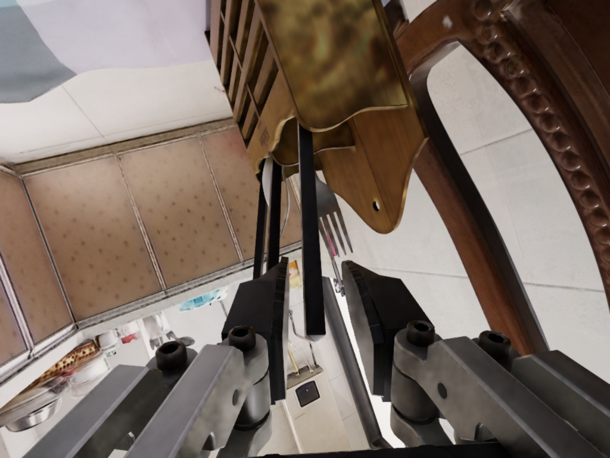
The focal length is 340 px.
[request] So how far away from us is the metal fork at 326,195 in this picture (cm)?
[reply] 30.9 centimeters
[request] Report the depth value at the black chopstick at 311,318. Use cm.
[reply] 11.9 centimeters
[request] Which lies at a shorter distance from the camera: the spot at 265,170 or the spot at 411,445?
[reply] the spot at 411,445
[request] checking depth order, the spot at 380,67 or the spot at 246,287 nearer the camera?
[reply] the spot at 246,287
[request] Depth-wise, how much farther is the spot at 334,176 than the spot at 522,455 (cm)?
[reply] 24.9 centimeters
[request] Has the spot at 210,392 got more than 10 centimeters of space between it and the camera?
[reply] no
